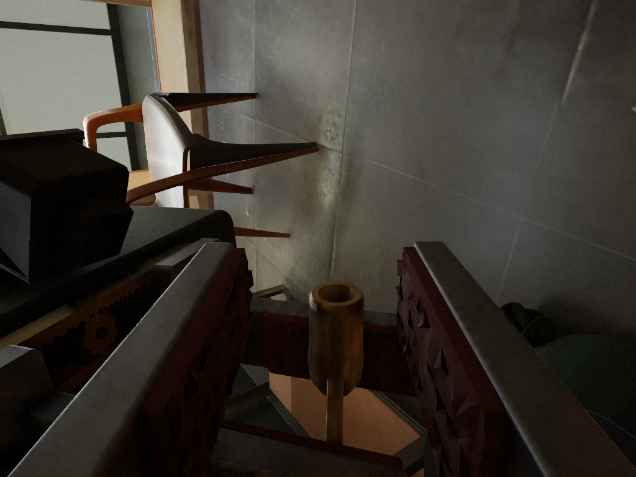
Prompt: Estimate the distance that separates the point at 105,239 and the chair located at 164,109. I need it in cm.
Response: 126.9 cm

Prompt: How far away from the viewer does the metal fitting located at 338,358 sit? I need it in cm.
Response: 7.0 cm

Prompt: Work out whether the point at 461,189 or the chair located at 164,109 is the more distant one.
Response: the chair located at 164,109

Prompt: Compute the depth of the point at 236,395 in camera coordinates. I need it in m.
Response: 1.712 m

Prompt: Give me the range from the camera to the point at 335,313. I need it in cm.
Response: 6.7 cm

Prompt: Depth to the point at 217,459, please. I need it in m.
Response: 0.060 m

